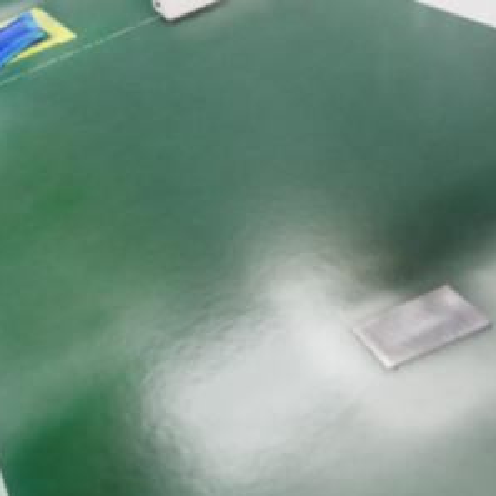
Which sits further from the lens, the blue sheet at pixel (2, 44) or the small flat plate at pixel (396, 325)? Answer in a sentence. I think the blue sheet.
what length is the small flat plate at pixel (396, 325)
(in millimetres) Answer in a sentence. I'd guess 75 millimetres.
